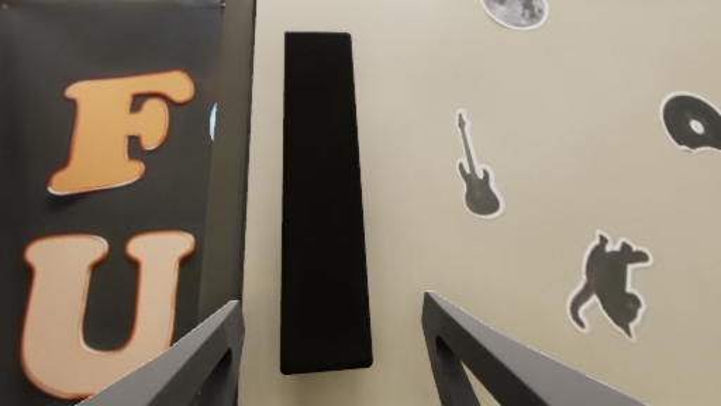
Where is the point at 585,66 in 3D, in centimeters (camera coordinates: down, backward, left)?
(-8.6, -20.5, -14.2)

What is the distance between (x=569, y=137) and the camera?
0.614 ft

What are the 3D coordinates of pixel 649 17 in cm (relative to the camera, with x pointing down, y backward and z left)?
(-12.9, -22.6, -20.1)

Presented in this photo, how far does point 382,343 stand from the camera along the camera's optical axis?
142 mm

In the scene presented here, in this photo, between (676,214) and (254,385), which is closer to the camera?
(254,385)

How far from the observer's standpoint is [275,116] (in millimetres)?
171

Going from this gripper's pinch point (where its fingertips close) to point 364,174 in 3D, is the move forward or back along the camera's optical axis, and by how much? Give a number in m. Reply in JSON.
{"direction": "forward", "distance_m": 0.054}

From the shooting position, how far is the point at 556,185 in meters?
0.176

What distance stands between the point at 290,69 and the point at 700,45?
280 millimetres

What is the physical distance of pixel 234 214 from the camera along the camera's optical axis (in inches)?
5.99

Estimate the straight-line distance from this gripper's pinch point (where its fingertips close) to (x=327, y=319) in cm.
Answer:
0.4

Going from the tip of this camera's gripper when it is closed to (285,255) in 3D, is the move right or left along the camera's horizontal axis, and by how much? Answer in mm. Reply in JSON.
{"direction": "left", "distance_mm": 18}

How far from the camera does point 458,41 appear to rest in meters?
0.201

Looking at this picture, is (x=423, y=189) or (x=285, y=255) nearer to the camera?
(x=285, y=255)

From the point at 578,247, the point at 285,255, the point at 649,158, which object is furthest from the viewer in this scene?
the point at 649,158

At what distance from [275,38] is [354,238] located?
0.135m

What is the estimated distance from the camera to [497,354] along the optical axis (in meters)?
0.069

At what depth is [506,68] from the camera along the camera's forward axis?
0.198 metres

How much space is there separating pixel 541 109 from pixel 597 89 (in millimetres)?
44

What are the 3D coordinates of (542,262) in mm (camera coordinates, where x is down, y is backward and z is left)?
(30, -162, -91)

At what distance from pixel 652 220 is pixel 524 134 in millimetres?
81

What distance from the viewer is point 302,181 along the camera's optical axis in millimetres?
124

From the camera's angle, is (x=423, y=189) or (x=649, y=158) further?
(x=649, y=158)

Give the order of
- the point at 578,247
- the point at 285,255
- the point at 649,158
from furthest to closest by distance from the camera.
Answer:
1. the point at 649,158
2. the point at 578,247
3. the point at 285,255

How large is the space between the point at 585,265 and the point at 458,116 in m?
0.101

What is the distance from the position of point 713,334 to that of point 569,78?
0.505 feet

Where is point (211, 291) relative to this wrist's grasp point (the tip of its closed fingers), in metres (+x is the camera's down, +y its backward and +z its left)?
(0.001, -0.029, 0.056)
